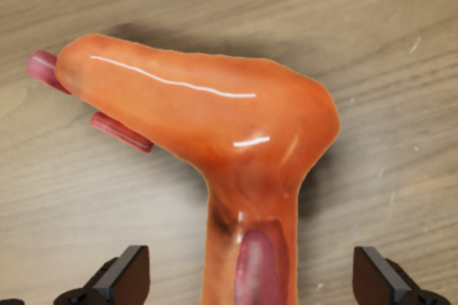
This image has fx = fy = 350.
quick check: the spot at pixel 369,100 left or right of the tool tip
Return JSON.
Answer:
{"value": "right"}
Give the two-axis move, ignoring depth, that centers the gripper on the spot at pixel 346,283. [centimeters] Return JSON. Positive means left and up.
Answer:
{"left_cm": -5.6, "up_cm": -3.7}
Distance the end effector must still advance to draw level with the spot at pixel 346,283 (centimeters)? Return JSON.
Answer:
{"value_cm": 5.0}
